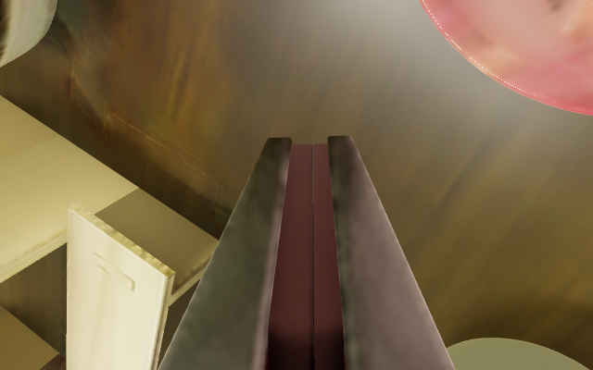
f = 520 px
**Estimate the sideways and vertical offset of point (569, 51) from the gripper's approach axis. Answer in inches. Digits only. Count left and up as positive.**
(-2.8, 0.5)

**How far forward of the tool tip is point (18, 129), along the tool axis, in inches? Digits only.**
9.4

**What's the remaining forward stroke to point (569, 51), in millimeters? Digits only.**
78

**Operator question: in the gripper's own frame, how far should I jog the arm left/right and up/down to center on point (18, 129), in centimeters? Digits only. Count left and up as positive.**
(18.2, -5.6)

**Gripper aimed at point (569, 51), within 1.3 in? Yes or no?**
No.

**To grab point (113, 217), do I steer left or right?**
left

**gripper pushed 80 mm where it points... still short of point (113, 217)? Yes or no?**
Yes.

